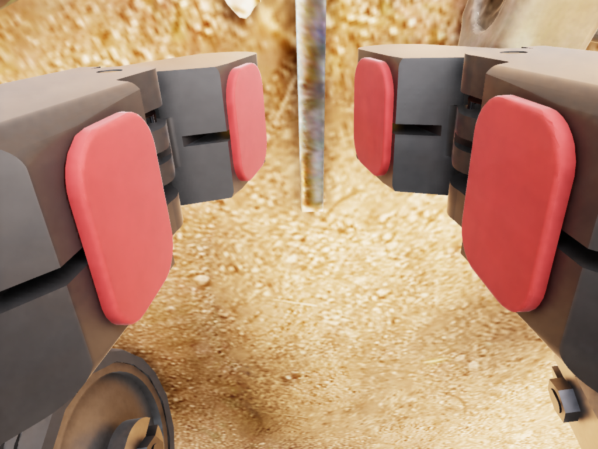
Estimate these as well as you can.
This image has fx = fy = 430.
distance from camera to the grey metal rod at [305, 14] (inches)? Around 6.3 inches
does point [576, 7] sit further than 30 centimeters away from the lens No
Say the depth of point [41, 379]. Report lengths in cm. Around 6.2 centimeters
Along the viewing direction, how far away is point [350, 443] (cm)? Around 41.4 centimeters
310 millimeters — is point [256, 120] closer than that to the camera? Yes
